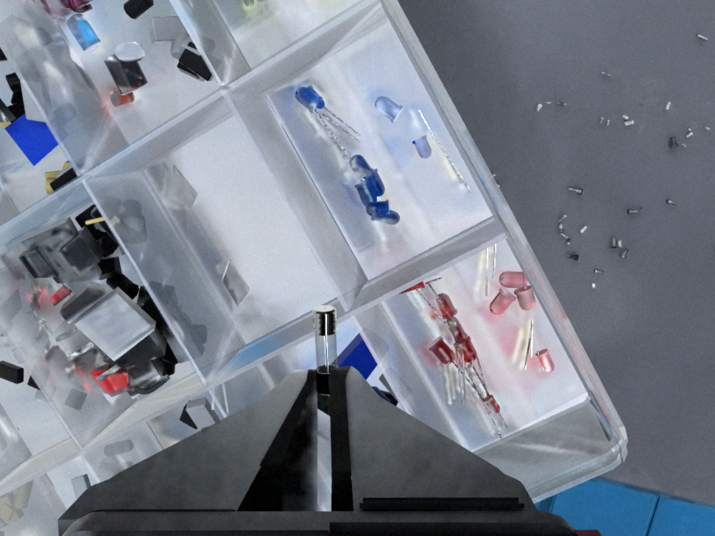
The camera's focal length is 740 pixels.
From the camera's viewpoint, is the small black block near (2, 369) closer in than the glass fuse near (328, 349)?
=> no
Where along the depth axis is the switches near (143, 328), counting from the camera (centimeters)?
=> 20.6cm
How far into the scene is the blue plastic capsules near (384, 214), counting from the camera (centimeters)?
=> 22.0cm
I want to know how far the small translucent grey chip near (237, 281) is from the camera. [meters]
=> 0.232m
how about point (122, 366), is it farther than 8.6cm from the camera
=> yes
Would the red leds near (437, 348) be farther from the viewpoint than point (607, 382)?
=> no
